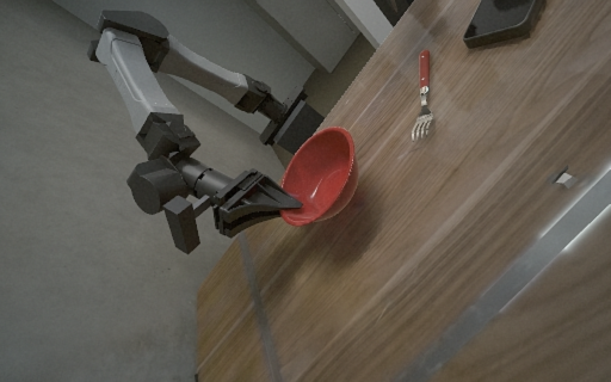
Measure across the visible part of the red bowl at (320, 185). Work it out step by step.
Physical size ≈ 15.3 cm
Opposite edges: (282, 217), (354, 145)
Size in pixels = √((354 - 282)² + (217 - 145)²) = 102 px
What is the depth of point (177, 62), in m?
0.576
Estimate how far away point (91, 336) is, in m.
0.506
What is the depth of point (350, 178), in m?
0.357
